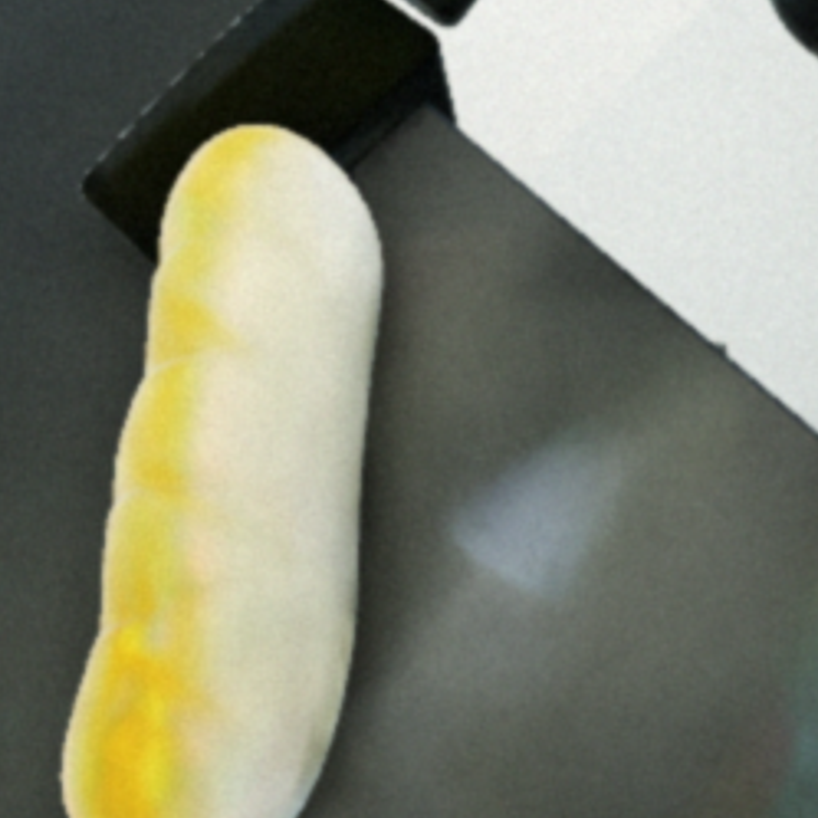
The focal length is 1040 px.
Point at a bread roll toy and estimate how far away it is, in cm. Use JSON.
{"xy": [215, 757], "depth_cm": 12.1}
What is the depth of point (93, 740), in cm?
12.4
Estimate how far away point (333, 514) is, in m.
0.13
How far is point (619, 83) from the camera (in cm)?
97.0
